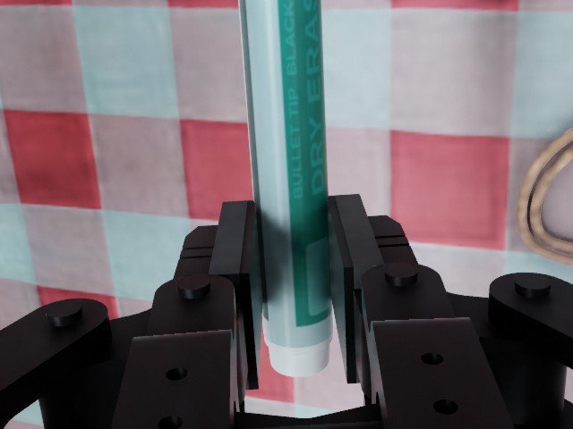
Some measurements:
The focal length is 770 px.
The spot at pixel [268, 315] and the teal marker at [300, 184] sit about 31 millimetres from each other.
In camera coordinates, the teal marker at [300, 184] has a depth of 146 millimetres.
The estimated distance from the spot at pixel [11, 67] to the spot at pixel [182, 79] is 76 millimetres.
